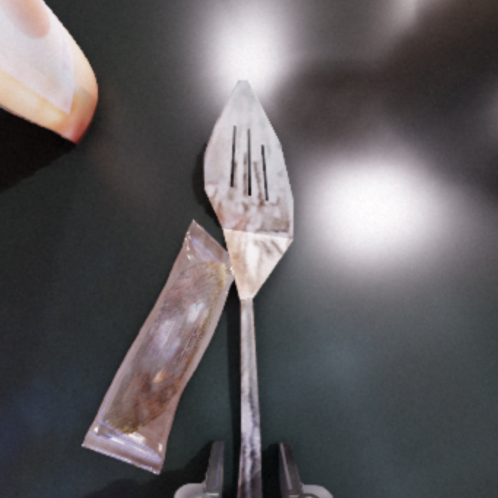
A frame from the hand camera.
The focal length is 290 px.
L/R offset from the jaws to the metal spatula at x=247, y=231	left: 2 mm
L/R offset from the jaws to pixel x=495, y=355	right: 145 mm
L/R offset from the jaws to pixel x=121, y=139	left: 90 mm
pixel x=495, y=355 forward offset from the jaw tips along the tool axis	9 mm
